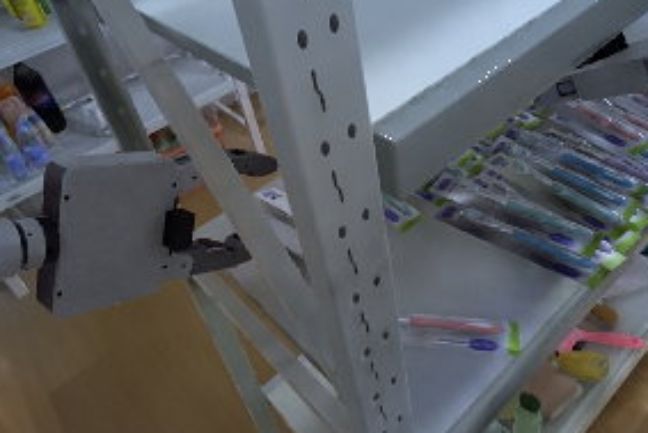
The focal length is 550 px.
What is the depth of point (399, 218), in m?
0.830
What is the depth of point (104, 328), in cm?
200.1
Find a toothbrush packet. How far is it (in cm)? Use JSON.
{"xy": [582, 237], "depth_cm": 71.5}
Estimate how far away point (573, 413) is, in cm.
102.2
